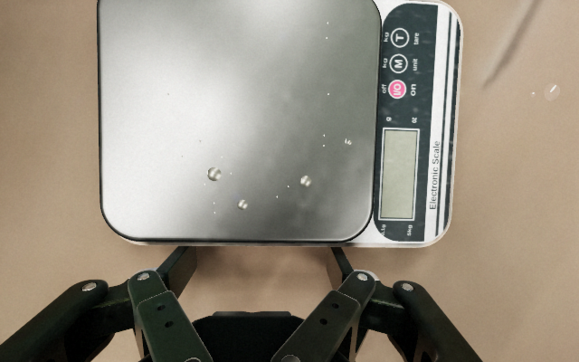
Which one is farther, camera-wise: the spot at [500, 100] or the spot at [425, 31]?
spot at [500, 100]
Camera-to-spot at [289, 83] range in inches?
4.5
What's the camera depth reading for the spot at [37, 115] in inches?
5.5
Tell me how far into the scene the spot at [530, 184] sits, measured from the camera. Use inches.
6.2
What's the z-distance of the spot at [552, 61] from the camera in inches?
6.1
